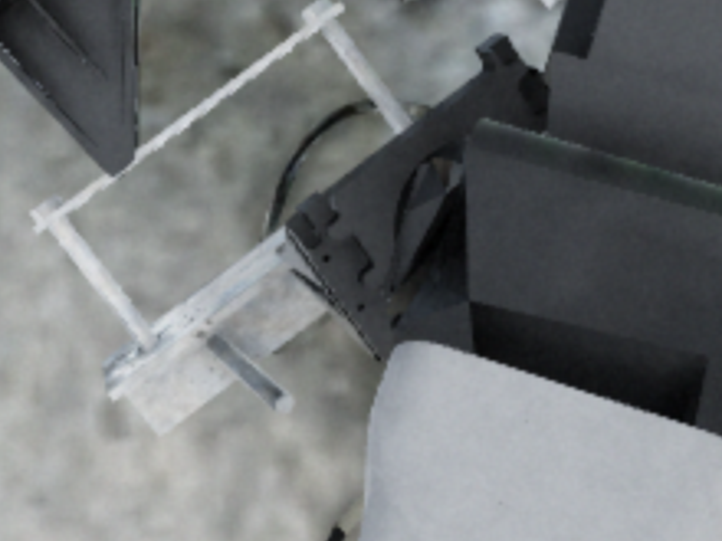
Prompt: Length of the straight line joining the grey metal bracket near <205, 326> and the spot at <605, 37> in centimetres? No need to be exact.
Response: 24 cm

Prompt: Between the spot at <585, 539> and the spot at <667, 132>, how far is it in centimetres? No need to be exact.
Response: 11 cm

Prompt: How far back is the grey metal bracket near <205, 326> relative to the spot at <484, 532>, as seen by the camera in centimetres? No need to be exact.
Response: 27 cm

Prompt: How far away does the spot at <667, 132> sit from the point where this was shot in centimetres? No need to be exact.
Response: 29 cm

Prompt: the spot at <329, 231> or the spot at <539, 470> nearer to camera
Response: the spot at <539, 470>

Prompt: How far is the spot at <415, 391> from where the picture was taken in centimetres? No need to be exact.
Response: 22 cm

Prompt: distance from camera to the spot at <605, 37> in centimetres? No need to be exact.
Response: 29 cm

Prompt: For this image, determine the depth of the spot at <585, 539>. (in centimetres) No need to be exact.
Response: 21 cm

